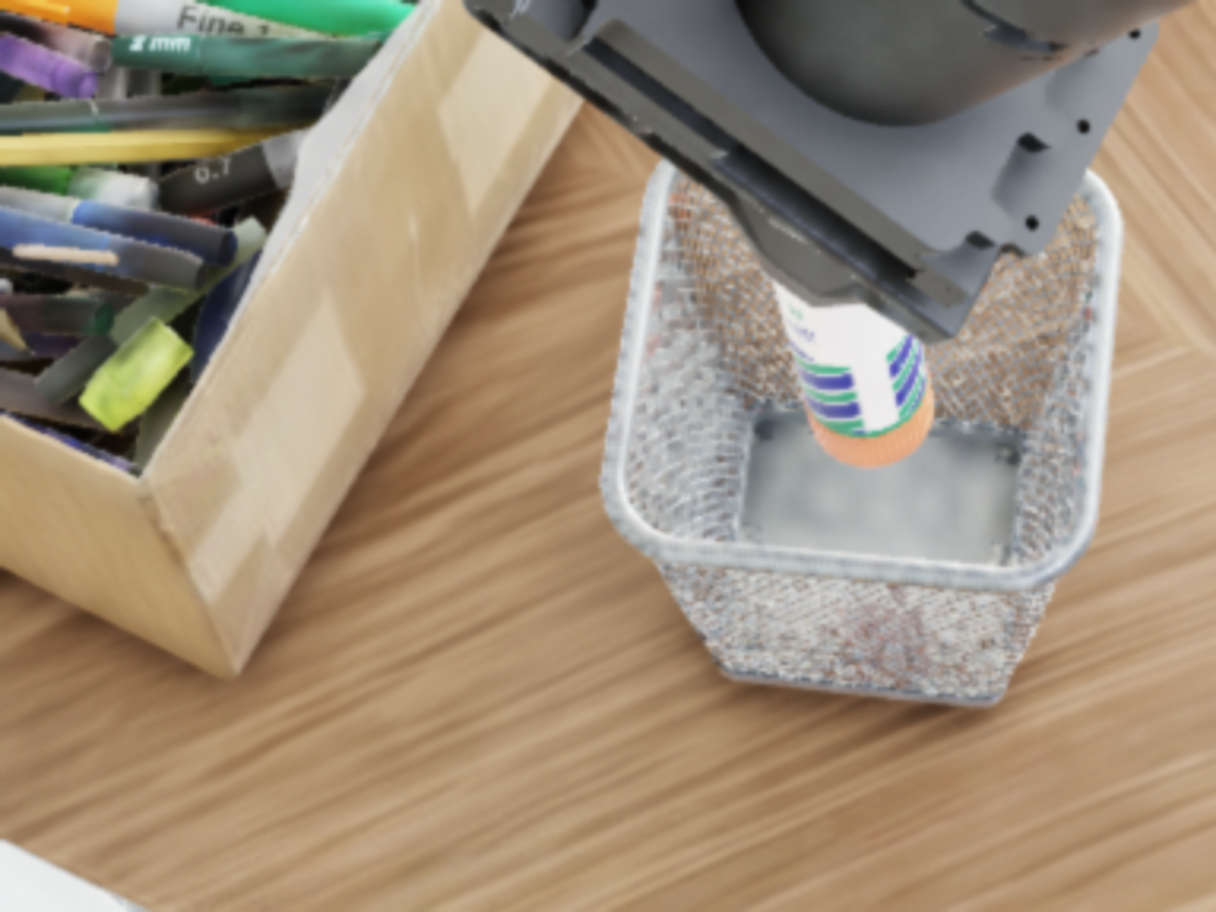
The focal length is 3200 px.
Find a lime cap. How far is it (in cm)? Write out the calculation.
Pixel: (134, 365)
Edge pixels: (95, 416), (175, 336)
Size in pixels = √((175 − 95)² + (416 − 336)²) = 113 px
Actual size ≈ 2.6 cm
Depth = focal length × actual size / size in pixels = 3200 × 2.6 / 113 = 73.6 cm
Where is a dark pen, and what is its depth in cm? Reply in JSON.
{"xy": [216, 115], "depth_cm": 76.1}
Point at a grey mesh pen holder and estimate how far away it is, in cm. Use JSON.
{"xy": [951, 530], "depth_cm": 75.5}
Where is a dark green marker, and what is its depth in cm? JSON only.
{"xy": [330, 55], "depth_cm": 74.3}
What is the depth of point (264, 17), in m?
0.769
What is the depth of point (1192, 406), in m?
0.767
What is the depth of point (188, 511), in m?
0.678
